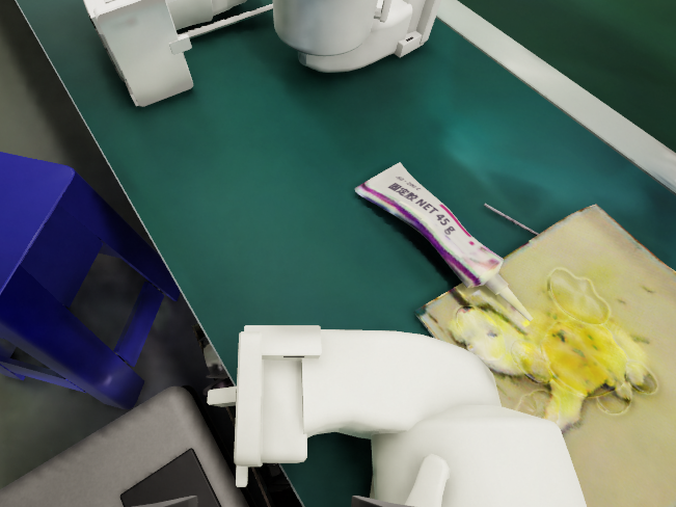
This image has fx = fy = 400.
Depth to the spot at [390, 272], please.
a: 32.3 centimeters
b: 15.5 centimeters
a

How far are the spot at [390, 272] and the spot at [267, 420] from each other?
a: 17.3 centimeters
b: 32.6 centimeters
a

Can you measure the spot at [454, 430] to the spot at [468, 145]?
a: 28.8 centimeters
b: 52.2 centimeters
c: 94.6 centimeters
a

depth of the spot at [267, 420]
a: 2.7 centimeters
b: 9.5 centimeters
c: 17.8 centimeters
d: 5.0 centimeters
c

